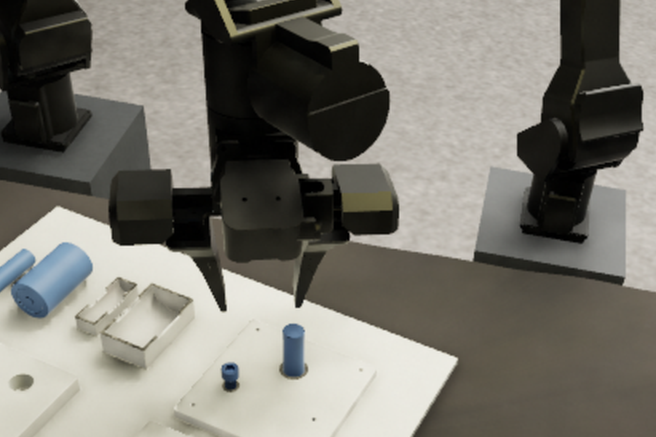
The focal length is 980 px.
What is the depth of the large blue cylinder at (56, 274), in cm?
76.1
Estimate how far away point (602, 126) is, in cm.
82.8
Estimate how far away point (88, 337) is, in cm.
75.8
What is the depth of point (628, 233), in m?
2.238
